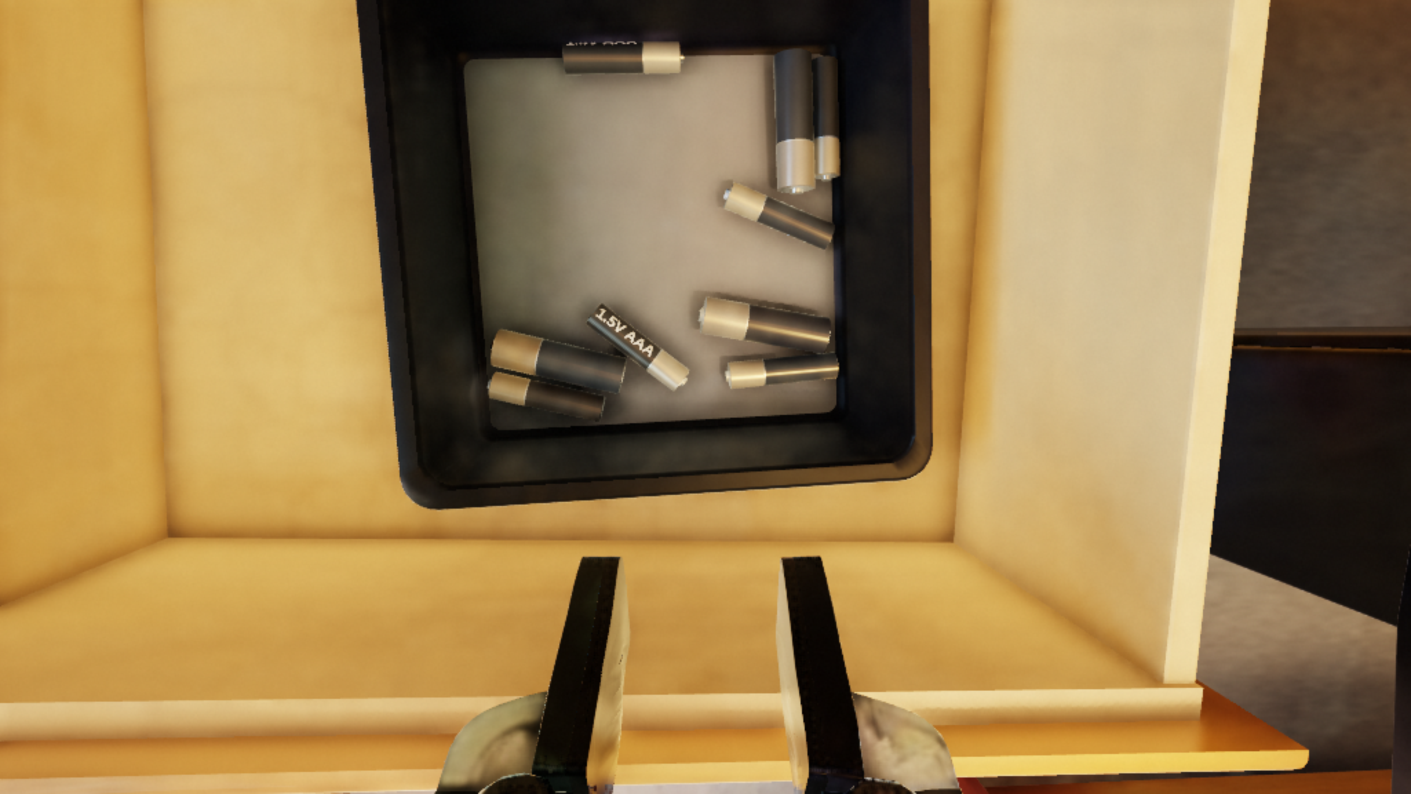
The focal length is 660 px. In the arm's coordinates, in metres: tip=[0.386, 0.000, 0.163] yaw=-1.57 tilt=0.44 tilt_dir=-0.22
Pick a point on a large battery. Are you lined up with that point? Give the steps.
Large battery: at (729, 324)
Where the gripper would land: (672, 473)
Error right in the picture ≈ 0.023 m
Error up in the picture ≈ 0.048 m
Picture right, in the arm's axes = (cos(yaw), sin(yaw)) = (cos(-1.57), sin(-1.57)) = (0.001, -1.000)
Picture up, in the arm's axes = (-sin(yaw), cos(yaw)) = (1.000, 0.001)
Move = error right × picture right + error up × picture up = 0.023 × (0.001, -1.000) + 0.048 × (1.000, 0.001) = (0.048, -0.023) m
Target = tip + move = (0.386, 0.000) + (0.048, -0.023) = (0.434, -0.023) m
Distance to move = √(0.048² + (-0.023)²) = 0.053 m
Lined up (within 0.02 m)? 0.053 ≥ 0.02, so no
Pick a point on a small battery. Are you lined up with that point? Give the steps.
Small battery: at (768, 215)
Where the gripper would land: (672, 473)
Error right in the picture ≈ 0.038 m
Error up in the picture ≈ 0.089 m
Picture right, in the arm's axes = (cos(yaw), sin(yaw)) = (cos(-1.57), sin(-1.57)) = (0.001, -1.000)
Picture up, in the arm's axes = (-sin(yaw), cos(yaw)) = (1.000, 0.001)
Move = error right × picture right + error up × picture up = 0.038 × (0.001, -1.000) + 0.089 × (1.000, 0.001) = (0.089, -0.038) m
Target = tip + move = (0.386, 0.000) + (0.089, -0.038) = (0.475, -0.038) m
Distance to move = √(0.089² + (-0.038)²) = 0.097 m
Lined up (within 0.02 m)? 0.097 ≥ 0.02, so no
